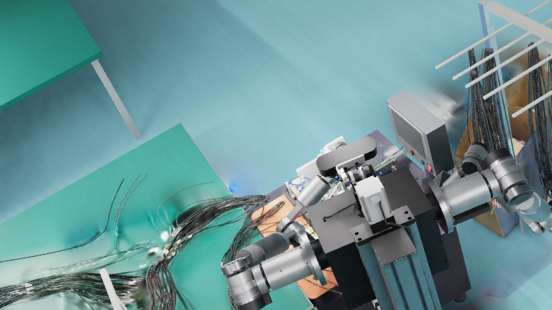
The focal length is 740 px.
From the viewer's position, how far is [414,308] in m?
1.686

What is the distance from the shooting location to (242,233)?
2628mm

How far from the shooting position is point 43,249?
2.952 meters

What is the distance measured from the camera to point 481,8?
2383 millimetres

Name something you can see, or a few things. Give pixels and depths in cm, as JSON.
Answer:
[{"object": "flat orange board", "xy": [276, 216], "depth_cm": 263.3}]

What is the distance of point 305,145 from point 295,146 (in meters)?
0.057

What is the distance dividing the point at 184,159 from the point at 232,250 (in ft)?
2.068

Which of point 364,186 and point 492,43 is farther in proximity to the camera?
point 492,43

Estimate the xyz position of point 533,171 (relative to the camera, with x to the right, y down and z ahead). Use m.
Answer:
(1.063, 0.070, 3.062)

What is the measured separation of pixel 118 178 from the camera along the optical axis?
3.150 metres

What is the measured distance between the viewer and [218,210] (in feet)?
9.043

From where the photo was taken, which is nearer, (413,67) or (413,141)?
(413,141)

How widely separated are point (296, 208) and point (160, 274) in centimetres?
69.7

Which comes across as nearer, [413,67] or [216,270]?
[216,270]

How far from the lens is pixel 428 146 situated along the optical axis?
7.483 feet

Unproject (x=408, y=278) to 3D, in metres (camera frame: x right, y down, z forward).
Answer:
(0.290, 0.271, 1.624)

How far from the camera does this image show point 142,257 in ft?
8.945

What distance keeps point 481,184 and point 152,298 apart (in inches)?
47.70
